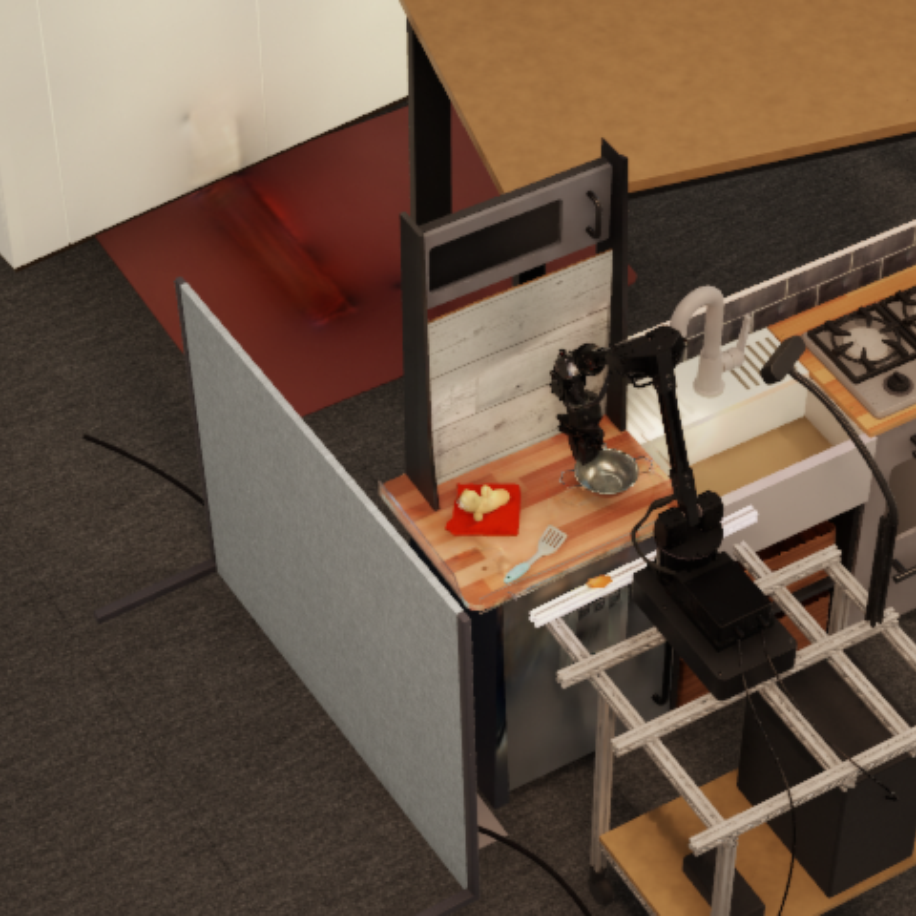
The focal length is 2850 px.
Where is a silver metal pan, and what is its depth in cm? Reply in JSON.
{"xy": [596, 478], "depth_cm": 424.0}
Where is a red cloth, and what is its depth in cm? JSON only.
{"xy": [466, 527], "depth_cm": 418.5}
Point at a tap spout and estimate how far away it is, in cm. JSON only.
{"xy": [716, 296], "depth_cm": 426.7}
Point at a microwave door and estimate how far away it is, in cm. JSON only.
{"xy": [495, 247], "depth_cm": 401.4}
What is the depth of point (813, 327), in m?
4.529
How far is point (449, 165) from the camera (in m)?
5.094
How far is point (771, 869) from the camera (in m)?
4.216
